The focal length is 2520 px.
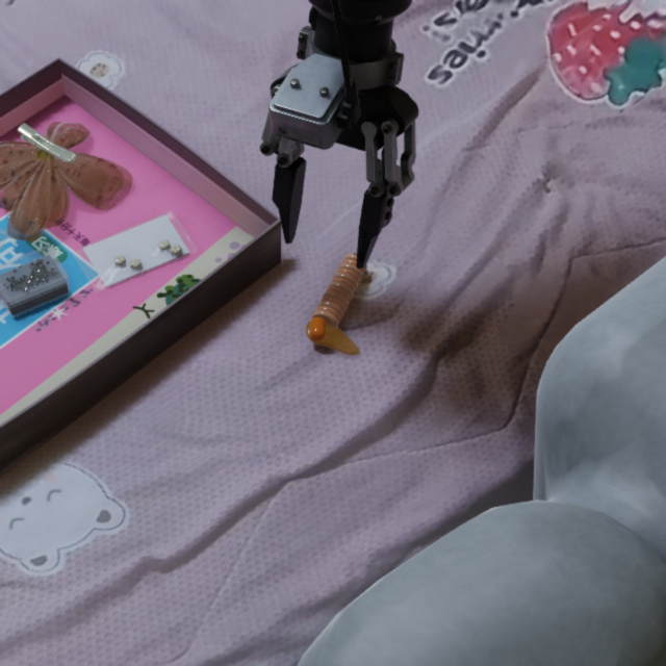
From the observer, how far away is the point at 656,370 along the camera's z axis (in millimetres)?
921

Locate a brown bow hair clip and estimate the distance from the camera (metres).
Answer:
(96, 184), 1.768 metres

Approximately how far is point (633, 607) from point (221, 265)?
2.785 ft

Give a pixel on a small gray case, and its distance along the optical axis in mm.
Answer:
(34, 271), 1712 mm

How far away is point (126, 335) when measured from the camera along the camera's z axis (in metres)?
1.70

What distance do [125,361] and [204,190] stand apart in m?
0.17

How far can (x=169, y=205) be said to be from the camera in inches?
69.67

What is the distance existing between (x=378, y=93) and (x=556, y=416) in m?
0.66

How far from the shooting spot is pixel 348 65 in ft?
4.93

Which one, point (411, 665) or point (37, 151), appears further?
point (37, 151)

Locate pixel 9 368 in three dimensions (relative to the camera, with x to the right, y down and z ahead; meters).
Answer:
(-0.215, 0.024, 1.682)

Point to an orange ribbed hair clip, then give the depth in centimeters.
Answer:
[327,331], 167.6 centimeters

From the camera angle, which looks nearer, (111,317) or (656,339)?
(656,339)

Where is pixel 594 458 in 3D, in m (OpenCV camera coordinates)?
(0.096, 0.046, 0.926)

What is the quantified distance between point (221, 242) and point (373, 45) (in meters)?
0.24

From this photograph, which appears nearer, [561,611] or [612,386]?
[561,611]

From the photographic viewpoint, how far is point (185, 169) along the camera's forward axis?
1.77 metres

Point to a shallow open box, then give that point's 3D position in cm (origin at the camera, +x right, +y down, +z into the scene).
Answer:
[187,306], at (-9.7, -1.8, 167.9)

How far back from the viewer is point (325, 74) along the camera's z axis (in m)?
1.54

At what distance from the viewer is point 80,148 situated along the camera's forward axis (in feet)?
5.94

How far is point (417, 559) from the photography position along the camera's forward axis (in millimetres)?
886
